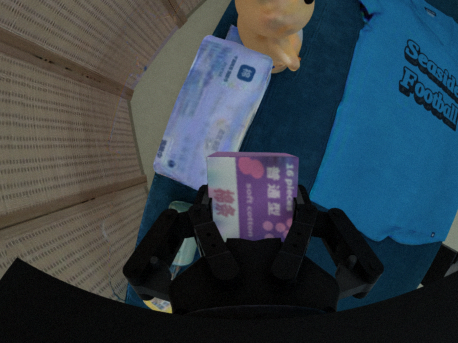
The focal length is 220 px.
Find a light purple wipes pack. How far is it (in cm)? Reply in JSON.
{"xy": [215, 105], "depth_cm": 26.6}
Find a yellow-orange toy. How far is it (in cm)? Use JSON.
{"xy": [283, 6], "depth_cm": 18.1}
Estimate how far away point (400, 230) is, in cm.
37.2
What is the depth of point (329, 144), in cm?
37.3
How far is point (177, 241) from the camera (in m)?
0.135
